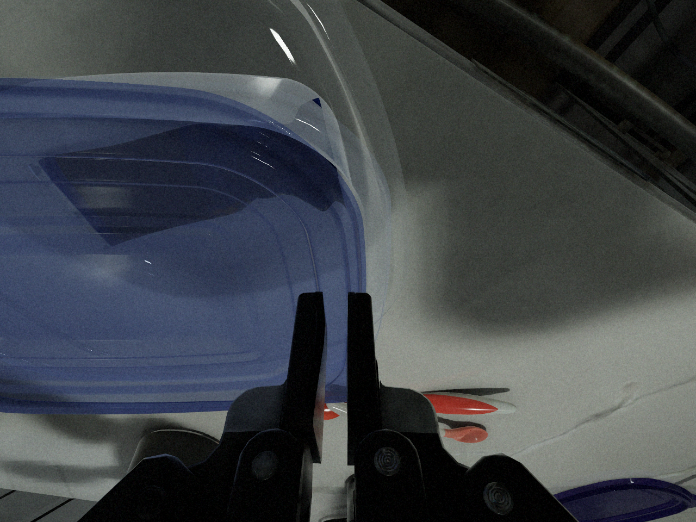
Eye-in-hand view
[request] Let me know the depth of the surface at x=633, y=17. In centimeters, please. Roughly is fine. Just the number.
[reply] 91
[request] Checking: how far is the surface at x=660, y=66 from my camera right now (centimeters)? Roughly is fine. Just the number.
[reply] 98
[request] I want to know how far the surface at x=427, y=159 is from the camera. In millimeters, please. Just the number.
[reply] 167
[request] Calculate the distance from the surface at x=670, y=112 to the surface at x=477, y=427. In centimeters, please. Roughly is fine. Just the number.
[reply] 27
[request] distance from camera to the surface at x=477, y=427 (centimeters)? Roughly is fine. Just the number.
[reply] 34
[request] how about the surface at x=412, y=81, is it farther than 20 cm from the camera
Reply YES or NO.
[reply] NO
